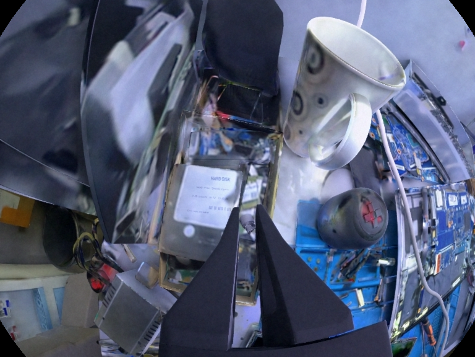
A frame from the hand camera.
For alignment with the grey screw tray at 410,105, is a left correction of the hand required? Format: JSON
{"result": false}

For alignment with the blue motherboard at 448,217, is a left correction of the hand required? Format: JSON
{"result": false}

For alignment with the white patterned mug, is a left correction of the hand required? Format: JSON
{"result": false}

